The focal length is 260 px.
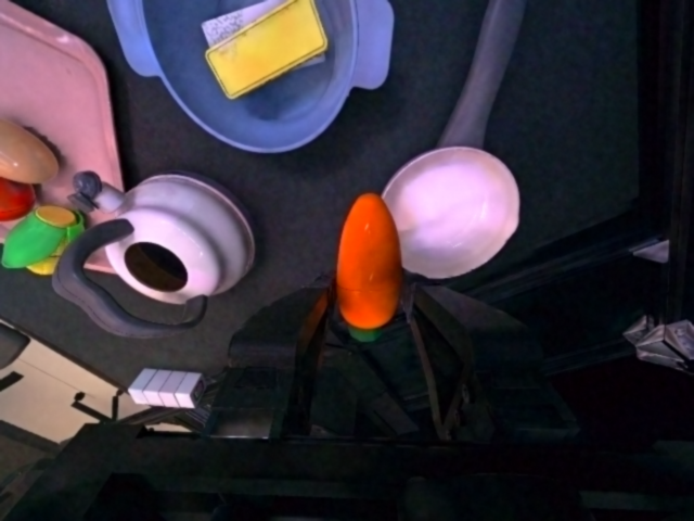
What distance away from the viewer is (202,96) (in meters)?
0.178

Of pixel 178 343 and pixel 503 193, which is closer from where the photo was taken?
pixel 503 193

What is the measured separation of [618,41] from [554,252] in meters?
0.172

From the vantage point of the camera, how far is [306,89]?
0.197 meters

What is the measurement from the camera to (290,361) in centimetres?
7.3

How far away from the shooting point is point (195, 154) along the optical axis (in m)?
0.229

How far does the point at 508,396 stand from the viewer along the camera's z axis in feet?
0.211

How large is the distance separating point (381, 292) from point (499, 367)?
0.201 feet

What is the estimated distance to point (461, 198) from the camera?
0.237 meters

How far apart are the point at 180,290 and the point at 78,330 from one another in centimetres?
28.0

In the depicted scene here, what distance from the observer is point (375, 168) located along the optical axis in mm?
229

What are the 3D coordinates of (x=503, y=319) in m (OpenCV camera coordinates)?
(0.048, 0.018, 0.079)

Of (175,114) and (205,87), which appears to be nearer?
(205,87)

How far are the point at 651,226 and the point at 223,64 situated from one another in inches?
15.28

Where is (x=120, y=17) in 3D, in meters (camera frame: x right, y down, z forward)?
(-0.125, -0.133, 0.141)

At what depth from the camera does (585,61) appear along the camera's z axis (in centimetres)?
18.4

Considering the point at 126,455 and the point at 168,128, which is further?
the point at 168,128
